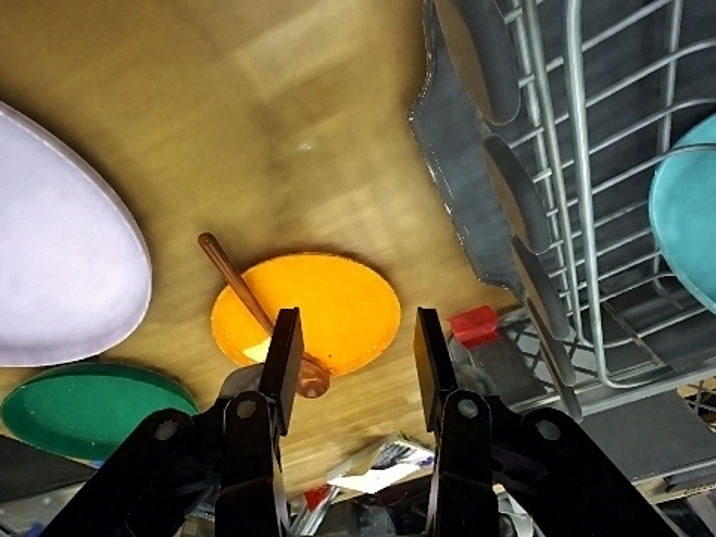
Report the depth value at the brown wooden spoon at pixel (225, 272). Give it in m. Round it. It's roughly 0.26 m from the lens.
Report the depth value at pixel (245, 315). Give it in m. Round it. It's roughly 0.32 m from the lens.
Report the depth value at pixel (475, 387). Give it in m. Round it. It's roughly 0.10 m from the lens.
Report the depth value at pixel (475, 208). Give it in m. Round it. It's roughly 0.25 m from the lens.
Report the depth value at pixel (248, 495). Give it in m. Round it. It's roughly 0.07 m from the lens.
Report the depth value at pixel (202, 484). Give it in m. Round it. It's roughly 0.09 m from the lens.
